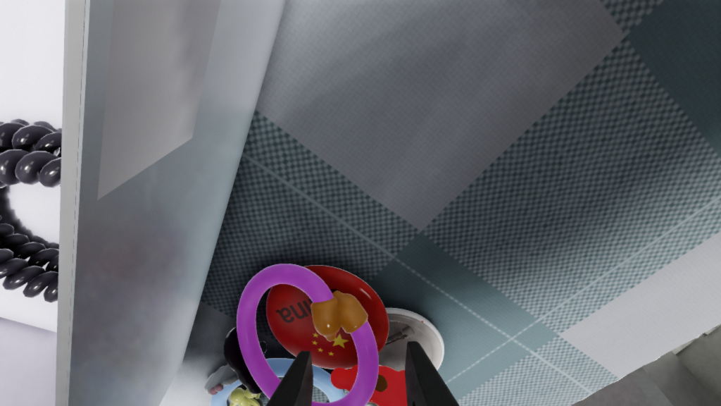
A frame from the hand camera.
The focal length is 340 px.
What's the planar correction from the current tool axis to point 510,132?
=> right 4.2 centimeters, up 6.3 centimeters
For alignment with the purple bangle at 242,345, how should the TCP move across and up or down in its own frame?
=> left 4.1 centimeters, down 1.0 centimeters
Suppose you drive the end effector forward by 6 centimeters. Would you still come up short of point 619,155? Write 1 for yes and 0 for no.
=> 0
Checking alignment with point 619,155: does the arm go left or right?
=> right
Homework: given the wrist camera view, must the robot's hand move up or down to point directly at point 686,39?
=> up
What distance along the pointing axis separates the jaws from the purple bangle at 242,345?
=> roughly 1.3 centimeters
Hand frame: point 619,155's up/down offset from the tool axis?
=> up 5.7 centimeters
